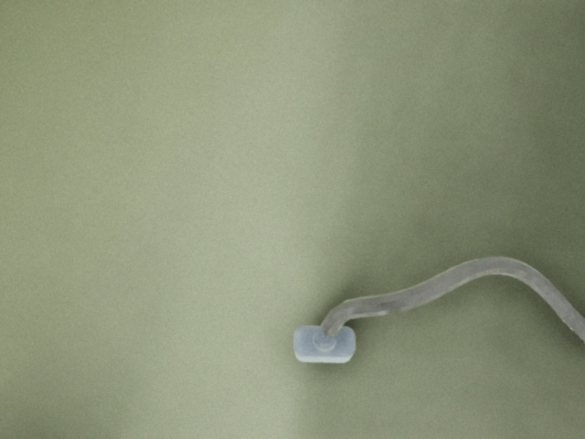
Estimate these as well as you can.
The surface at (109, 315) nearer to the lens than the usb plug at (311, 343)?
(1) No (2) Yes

1

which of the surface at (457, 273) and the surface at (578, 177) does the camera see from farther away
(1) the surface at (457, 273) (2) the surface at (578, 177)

2

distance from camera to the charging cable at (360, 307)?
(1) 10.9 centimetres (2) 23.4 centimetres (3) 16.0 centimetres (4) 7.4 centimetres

1

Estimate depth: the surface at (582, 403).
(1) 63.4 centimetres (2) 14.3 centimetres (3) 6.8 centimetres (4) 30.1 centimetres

2

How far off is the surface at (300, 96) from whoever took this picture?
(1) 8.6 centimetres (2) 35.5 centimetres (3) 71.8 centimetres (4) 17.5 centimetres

4

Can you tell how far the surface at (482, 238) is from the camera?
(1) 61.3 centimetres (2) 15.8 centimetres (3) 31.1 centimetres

2

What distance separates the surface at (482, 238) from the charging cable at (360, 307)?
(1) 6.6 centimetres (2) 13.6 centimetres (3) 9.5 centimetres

1

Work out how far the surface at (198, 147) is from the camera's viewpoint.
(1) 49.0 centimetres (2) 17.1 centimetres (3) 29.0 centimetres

2

